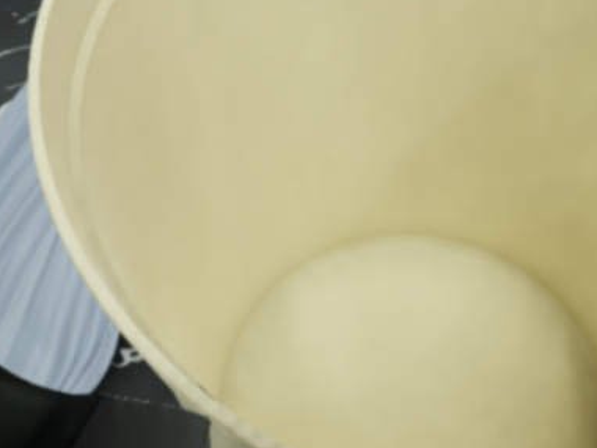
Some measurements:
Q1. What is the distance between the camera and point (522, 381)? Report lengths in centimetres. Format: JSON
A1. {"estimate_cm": 41.8}

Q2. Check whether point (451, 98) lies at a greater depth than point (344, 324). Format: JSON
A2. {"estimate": false}

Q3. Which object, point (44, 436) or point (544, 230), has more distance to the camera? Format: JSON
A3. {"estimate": "point (544, 230)"}

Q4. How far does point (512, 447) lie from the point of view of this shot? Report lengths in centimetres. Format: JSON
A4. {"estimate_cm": 40.0}

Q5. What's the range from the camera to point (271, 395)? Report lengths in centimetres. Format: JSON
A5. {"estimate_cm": 41.5}

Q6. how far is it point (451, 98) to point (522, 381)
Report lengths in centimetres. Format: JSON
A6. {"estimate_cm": 14.8}

